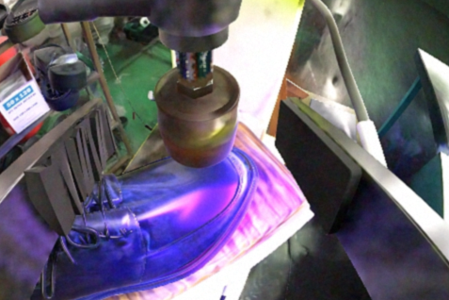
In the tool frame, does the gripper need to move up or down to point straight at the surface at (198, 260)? Go down.
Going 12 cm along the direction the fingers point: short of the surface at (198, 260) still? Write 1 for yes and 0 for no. 0
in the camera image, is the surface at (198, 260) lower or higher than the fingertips The surface at (198, 260) is lower in the camera image.
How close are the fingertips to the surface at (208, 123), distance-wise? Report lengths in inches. The gap is 0.6 in.
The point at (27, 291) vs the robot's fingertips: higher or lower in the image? In the image, the point at (27, 291) appears lower than the robot's fingertips.
